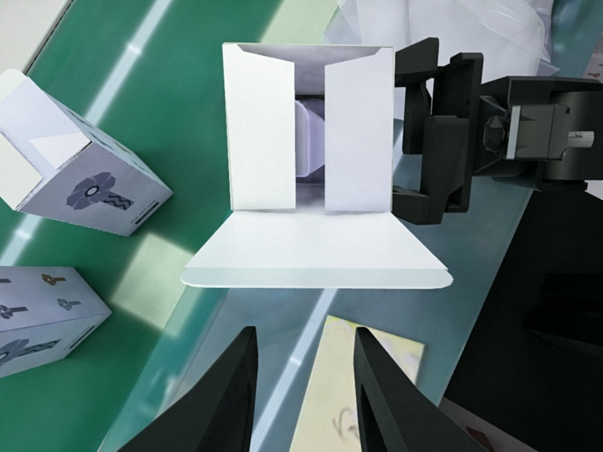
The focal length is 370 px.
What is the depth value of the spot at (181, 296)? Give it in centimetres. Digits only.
40.6
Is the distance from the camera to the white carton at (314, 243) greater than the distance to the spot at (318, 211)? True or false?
False.
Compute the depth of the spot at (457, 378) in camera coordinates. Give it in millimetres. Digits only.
865
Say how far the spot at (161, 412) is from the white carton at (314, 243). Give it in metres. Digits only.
0.364
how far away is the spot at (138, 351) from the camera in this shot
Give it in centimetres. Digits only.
40.3
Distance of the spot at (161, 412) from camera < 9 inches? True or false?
False.
